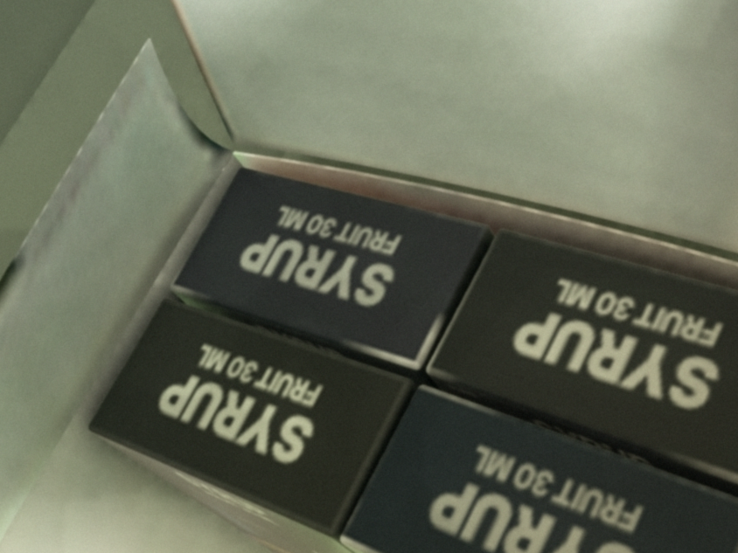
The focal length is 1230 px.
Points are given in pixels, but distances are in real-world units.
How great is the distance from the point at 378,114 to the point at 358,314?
0.031 m

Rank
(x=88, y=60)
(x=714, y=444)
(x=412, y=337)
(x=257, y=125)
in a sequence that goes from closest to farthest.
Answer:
(x=714, y=444) < (x=412, y=337) < (x=257, y=125) < (x=88, y=60)

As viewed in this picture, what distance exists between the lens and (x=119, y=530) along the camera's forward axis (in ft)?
0.706

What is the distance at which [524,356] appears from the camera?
0.173m

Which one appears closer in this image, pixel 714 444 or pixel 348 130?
pixel 714 444

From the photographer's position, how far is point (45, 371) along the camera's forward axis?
0.638ft

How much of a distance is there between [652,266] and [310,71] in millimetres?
60

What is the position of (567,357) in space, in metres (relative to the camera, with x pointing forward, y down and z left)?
(0.170, 0.011, -0.028)

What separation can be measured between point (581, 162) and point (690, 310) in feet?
0.083

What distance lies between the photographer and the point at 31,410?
19.4cm

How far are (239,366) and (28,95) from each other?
120 millimetres

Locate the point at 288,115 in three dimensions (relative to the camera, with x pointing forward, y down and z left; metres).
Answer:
(0.201, -0.026, 0.013)

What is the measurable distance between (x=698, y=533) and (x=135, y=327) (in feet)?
0.331

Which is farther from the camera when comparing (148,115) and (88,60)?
(88,60)

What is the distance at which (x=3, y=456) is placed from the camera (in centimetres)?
19.1

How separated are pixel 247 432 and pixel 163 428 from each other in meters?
0.016

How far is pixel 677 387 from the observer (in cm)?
16.1

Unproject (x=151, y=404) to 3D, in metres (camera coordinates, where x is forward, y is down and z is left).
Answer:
(0.197, 0.020, 0.035)

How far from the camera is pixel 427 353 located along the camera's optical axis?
0.181m

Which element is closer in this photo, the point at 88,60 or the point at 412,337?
the point at 412,337

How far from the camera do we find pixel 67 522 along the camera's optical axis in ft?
0.672

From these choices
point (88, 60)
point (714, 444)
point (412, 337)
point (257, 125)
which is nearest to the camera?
point (714, 444)

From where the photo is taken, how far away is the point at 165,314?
8.11 inches
